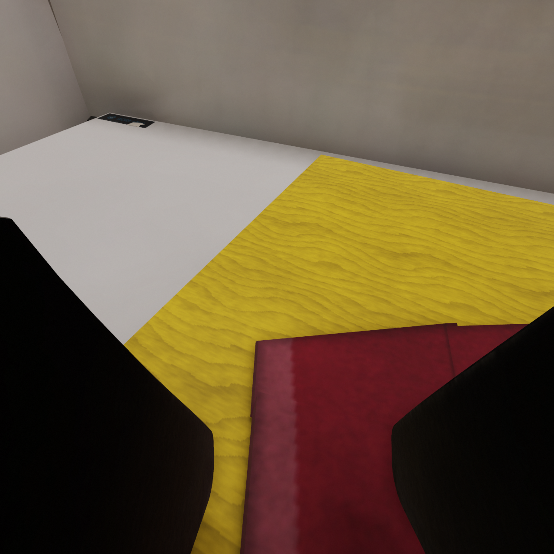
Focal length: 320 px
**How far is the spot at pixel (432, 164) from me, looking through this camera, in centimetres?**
approximately 42.9 centimetres

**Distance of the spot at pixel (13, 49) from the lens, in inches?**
approximately 19.3 inches

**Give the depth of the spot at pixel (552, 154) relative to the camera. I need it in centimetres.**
approximately 37.2 centimetres

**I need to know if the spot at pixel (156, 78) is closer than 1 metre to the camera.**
yep

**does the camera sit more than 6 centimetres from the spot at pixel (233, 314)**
yep

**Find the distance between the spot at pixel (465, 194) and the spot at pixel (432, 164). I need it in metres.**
approximately 0.247 metres

